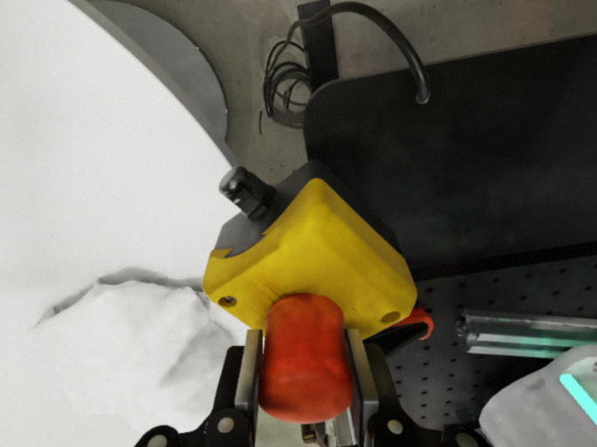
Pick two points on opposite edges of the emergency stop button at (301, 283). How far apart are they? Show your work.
Real span ≈ 9.6 cm
Edges: (234, 317), (396, 237)
Span in pixels = √((396 - 234)² + (317 - 237)²) = 181 px
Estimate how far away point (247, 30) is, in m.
0.900
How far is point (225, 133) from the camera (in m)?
1.044
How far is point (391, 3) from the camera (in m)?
0.876
